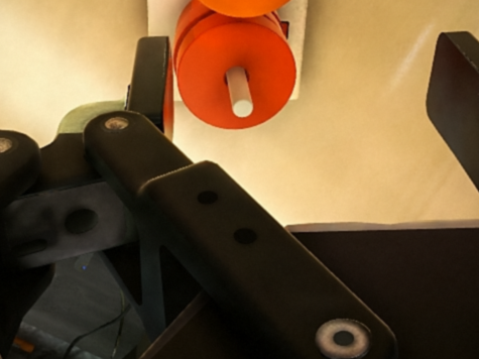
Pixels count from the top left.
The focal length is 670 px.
Point (x=331, y=23) lies to the gripper's right.
Point (x=395, y=134) lies to the gripper's right.
Point (x=334, y=195) lies to the gripper's right.
For the fingertips to be even with point (x=395, y=134), the arm must advance 3in.
Counting only the direction the gripper points, point (x=334, y=195) is ahead of the jaw tips by 3in.
Counting only the direction the gripper points, point (x=331, y=23) is ahead of the jaw tips by 3in.
